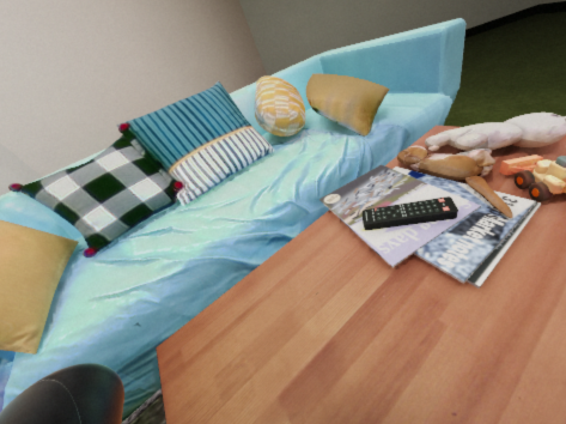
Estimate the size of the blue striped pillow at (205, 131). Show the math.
Physical size ≈ 42.7 cm
Edge pixels: (152, 164), (240, 110)
Size in pixels = √((240 - 152)² + (164 - 110)²) = 103 px
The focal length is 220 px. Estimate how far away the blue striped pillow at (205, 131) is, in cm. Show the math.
Distance from the camera = focal length · physical size / size in pixels = 220 · 42.7 / 103 = 91.2 cm
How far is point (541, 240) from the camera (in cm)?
33.5
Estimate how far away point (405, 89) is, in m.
1.082
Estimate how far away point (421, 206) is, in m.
0.409
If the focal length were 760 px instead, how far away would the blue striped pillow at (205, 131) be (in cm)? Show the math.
Distance from the camera = focal length · physical size / size in pixels = 760 · 42.7 / 103 = 315.1 cm
